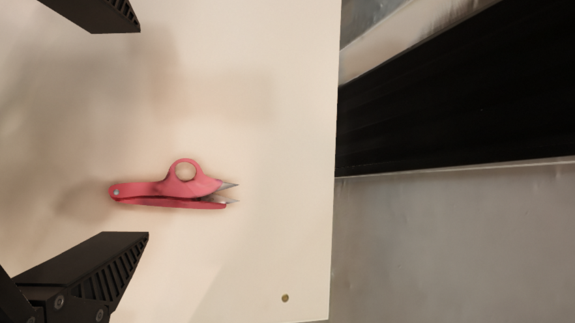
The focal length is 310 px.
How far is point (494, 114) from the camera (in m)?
0.403
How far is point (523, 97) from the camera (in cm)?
37.3
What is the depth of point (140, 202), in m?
0.265
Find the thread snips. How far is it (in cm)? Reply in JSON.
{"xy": [199, 185], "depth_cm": 28.3}
